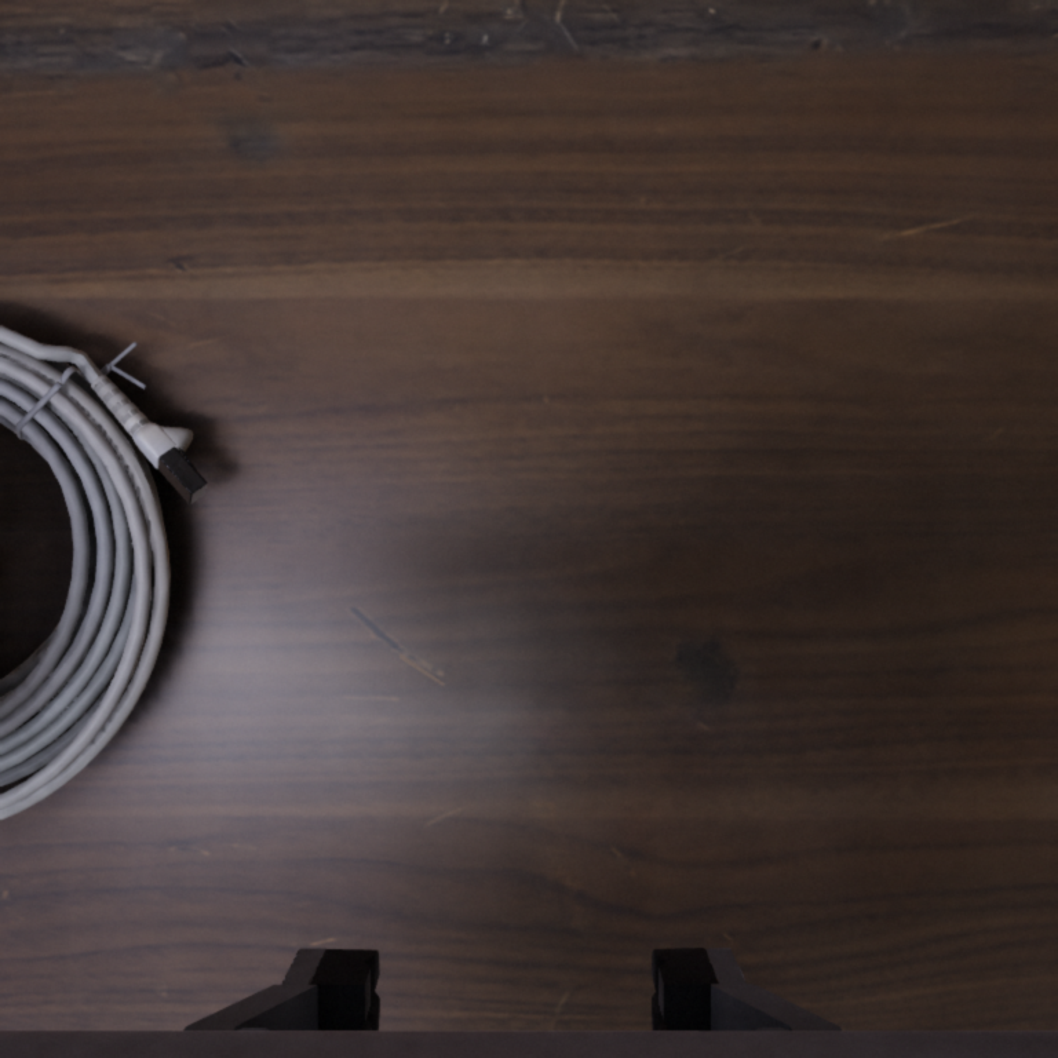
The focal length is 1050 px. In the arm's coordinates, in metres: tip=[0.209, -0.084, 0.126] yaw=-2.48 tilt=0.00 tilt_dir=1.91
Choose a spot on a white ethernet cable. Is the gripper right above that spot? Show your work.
White ethernet cable: pixel (101, 606)
Where the gripper would land: (521, 763)
Error right in the picture ≈ -0.132 m
Error up in the picture ≈ 0.057 m
Picture right, in the arm's axes = (cos(yaw), sin(yaw)) = (cos(-2.48), sin(-2.48)) = (-0.789, -0.614)
Picture up, in the arm's axes = (-sin(yaw), cos(yaw)) = (0.614, -0.789)
Move = error right · picture right + error up · picture up = -0.132 · (-0.789, -0.614) + 0.057 · (0.614, -0.789) = (0.139, 0.036) m
Target = tip + move = (0.209, -0.084) + (0.139, 0.036) = (0.348, -0.048) m
Length of the move = √(0.139² + 0.036²) = 0.144 m
Lined up (within 0.02 m)? 0.144 ≥ 0.02, so no
